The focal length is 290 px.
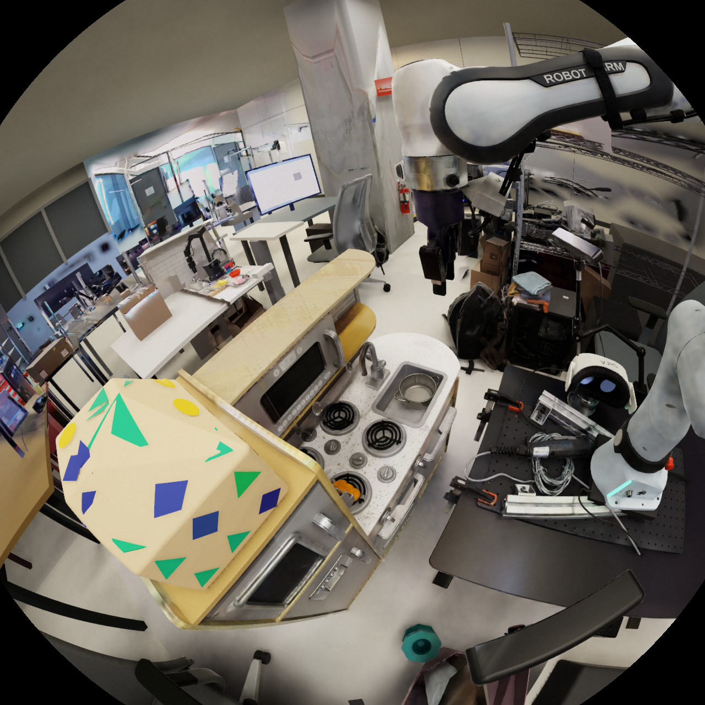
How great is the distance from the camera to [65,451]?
0.584ft

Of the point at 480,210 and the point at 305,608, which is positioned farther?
the point at 305,608

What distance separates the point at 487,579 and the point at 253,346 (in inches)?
26.68

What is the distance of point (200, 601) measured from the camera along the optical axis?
21.3 cm

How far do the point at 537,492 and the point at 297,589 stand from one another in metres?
0.518

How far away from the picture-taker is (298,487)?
32.1 centimetres

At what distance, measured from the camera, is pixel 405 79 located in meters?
0.225

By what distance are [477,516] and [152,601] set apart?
1.656 m

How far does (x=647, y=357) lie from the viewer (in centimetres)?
87.9

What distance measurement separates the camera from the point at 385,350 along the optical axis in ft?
3.708

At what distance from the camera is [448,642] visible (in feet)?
2.195

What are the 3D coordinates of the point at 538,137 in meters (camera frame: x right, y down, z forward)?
(0.192, -0.221, 0.195)

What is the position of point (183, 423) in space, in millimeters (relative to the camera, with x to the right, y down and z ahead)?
(-160, 67, 235)

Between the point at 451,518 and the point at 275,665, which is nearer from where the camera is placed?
the point at 451,518

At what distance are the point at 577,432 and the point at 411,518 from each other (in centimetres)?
84.9

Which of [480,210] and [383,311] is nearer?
[480,210]

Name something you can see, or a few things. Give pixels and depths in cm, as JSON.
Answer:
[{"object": "white vr headset", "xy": [611, 390], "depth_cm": 53.2}, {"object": "toy appliance door", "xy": [301, 554], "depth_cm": 36.1}, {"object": "desk chair", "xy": [362, 233], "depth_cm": 205.6}, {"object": "house-shaped box", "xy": [171, 524], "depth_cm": 18.3}, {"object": "grey cable", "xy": [569, 466], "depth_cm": 49.2}, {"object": "silver pot", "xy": [421, 390], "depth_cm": 103.3}]

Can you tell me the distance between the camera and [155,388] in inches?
11.00
